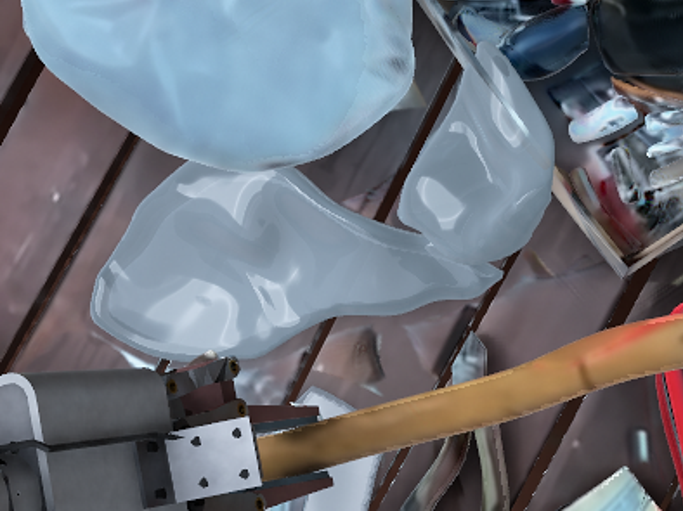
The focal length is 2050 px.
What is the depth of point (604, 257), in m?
1.136
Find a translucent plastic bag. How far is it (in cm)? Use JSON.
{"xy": [236, 288], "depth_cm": 111.9}
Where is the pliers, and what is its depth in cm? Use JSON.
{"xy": [437, 473], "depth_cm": 110.4}
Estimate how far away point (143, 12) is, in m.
1.006
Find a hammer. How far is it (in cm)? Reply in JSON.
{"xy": [484, 402], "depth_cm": 91.5}
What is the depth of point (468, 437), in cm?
111.1
